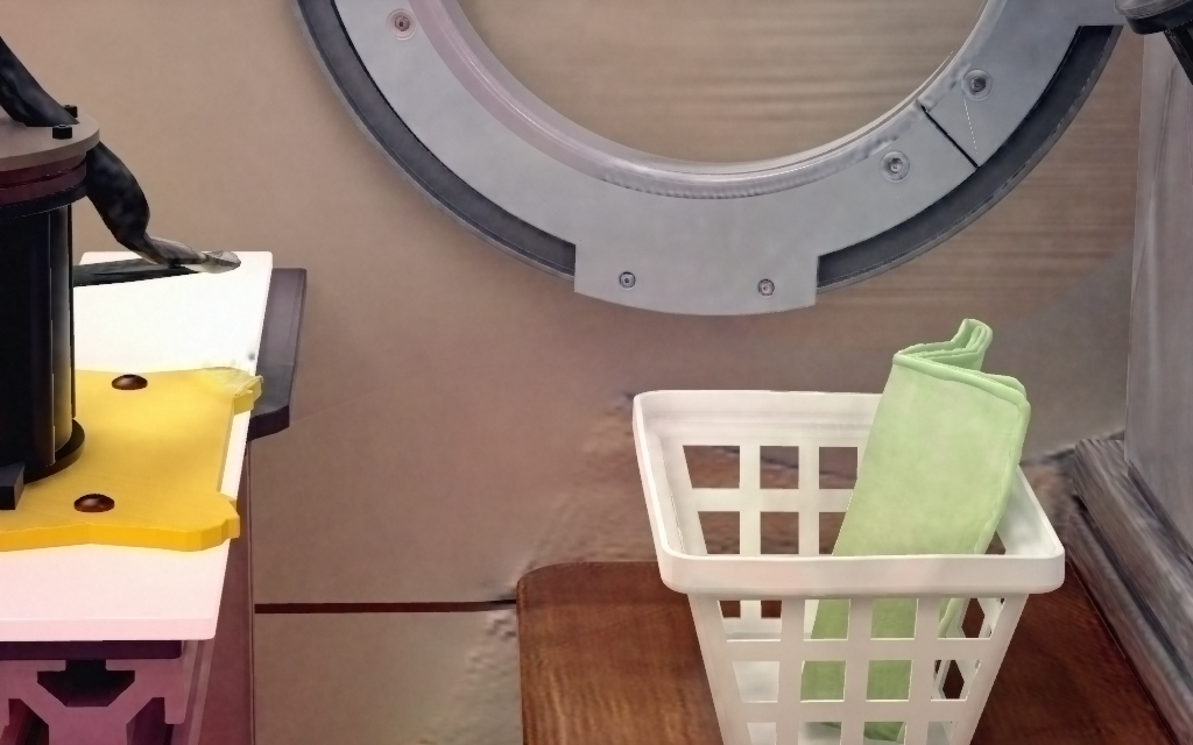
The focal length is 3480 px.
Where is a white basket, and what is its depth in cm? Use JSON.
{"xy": [740, 655], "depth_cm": 86.0}
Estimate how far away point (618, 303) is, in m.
0.982
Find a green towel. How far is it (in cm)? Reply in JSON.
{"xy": [937, 408], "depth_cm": 88.2}
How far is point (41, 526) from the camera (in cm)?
74.4
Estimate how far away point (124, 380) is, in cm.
85.2
